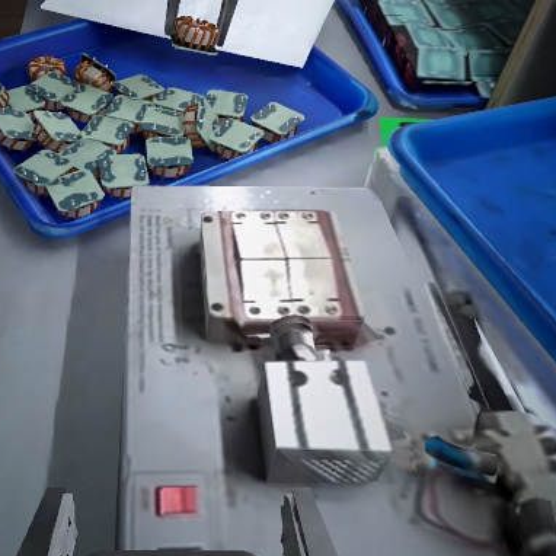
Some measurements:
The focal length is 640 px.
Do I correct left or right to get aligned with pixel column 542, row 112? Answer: right
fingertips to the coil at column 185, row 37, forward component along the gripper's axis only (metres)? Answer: 0.395 m
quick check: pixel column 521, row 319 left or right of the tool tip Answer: right
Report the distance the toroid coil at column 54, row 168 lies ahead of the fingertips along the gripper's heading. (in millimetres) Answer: 360 mm
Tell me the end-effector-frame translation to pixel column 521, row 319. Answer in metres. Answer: right 0.191 m, down 0.030 m, forward 0.202 m
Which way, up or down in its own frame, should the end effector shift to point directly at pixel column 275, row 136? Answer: up
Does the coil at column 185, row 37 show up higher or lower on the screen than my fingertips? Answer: higher
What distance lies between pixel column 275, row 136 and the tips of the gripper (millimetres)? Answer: 430 mm
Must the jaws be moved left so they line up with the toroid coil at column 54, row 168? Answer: yes
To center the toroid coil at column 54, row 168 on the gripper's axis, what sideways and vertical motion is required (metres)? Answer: left 0.099 m, up 0.031 m
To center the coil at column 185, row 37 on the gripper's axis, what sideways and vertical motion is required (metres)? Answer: right 0.001 m, up 0.125 m
